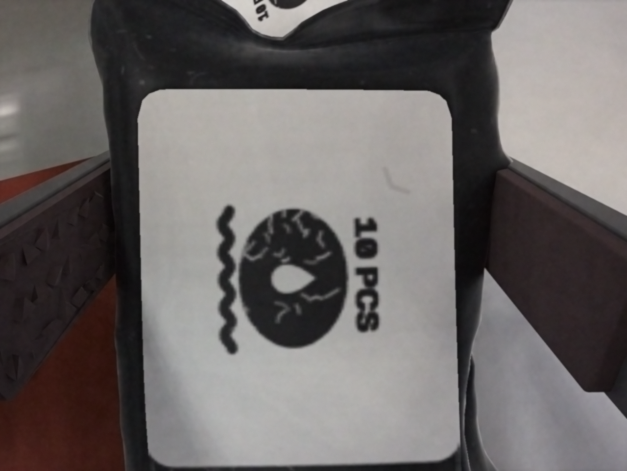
What's the distance from my viewpoint to the spot at [497, 134] (millimeters)? -> 79
What's the distance from my viewpoint to the spot at [398, 296] (millimeters)? -> 71
What's the distance from my viewpoint to the spot at [187, 300] (millimeters)? -> 69
What's the distance from my viewpoint to the spot at [101, 73] (millimeters)? -> 75
What's the distance from my viewpoint to the spot at [221, 325] (millimeters)? -> 70
What's the distance from my viewpoint to the spot at [427, 276] (millimeters)? -> 71
Checking: how far is the spot at [275, 388] from my camera right now (millimeters)? -> 70
Now find how far the spot at [101, 73] is from the spot at [221, 325]. Answer in millimeters. -> 50
